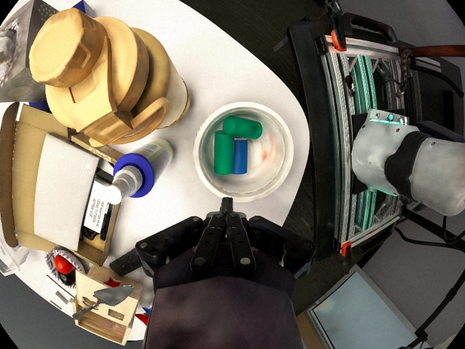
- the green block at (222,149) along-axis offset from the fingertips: 10.3 cm.
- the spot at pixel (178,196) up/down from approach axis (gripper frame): Down 5.3 cm.
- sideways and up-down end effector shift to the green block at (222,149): Left 1.0 cm, up 4.1 cm.
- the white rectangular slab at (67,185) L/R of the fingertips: Left.
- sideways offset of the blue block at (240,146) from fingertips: Right 1.7 cm.
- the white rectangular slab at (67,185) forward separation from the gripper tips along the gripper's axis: 5.2 cm.
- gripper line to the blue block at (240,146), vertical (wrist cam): Up 4.1 cm.
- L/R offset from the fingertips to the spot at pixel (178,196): Left 9.5 cm.
